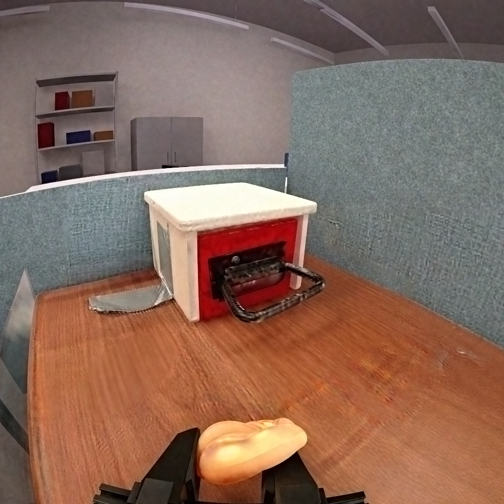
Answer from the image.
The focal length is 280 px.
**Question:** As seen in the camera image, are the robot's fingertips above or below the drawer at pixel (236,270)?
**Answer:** below

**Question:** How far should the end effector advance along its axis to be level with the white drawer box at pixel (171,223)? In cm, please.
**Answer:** 13.3 cm

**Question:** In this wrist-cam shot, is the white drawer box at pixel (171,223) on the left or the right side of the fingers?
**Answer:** left

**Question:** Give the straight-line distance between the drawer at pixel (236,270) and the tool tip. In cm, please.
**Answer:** 16.9 cm

